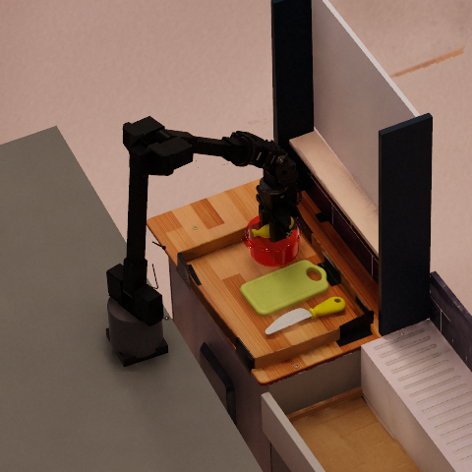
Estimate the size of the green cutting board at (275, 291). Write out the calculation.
Physical size ≈ 13.9 cm
Opposite edges: (247, 303), (325, 271)
Size in pixels = √((325 − 247)² + (303 − 271)²) = 84 px
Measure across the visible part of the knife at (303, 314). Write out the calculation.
Physical size ≈ 12.7 cm
Opposite edges: (269, 326), (345, 301)
Size in pixels = √((345 − 269)² + (326 − 301)²) = 80 px
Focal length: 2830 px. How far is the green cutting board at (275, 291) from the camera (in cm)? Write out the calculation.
Distance from the camera = focal length × physical size ÷ size in pixels = 2830 × 13.9 ÷ 84 = 468.3 cm
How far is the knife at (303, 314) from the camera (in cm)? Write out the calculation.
Distance from the camera = focal length × physical size ÷ size in pixels = 2830 × 12.7 ÷ 80 = 449.3 cm
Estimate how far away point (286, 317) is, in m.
4.440
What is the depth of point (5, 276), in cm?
450.3
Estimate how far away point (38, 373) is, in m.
4.348
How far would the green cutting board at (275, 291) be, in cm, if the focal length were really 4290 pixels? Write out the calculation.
Distance from the camera = focal length × physical size ÷ size in pixels = 4290 × 13.9 ÷ 84 = 709.9 cm
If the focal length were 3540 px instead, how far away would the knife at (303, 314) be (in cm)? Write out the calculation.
Distance from the camera = focal length × physical size ÷ size in pixels = 3540 × 12.7 ÷ 80 = 562.0 cm
